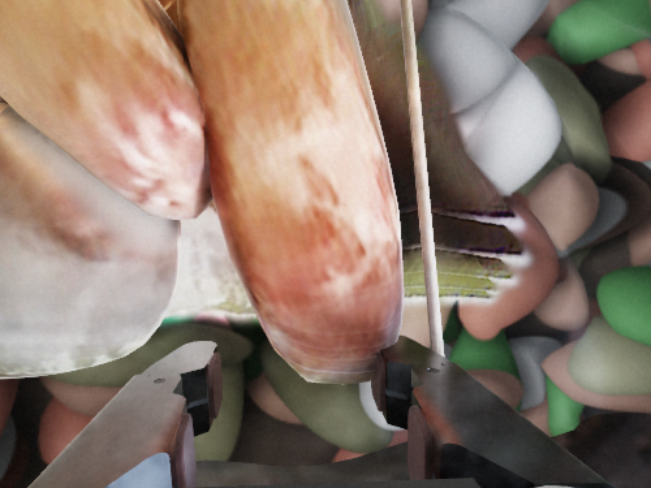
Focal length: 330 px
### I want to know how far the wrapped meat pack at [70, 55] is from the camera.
Maybe 153 millimeters.

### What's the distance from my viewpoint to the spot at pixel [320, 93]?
176 millimeters.

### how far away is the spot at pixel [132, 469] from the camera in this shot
Depth: 72 millimeters.

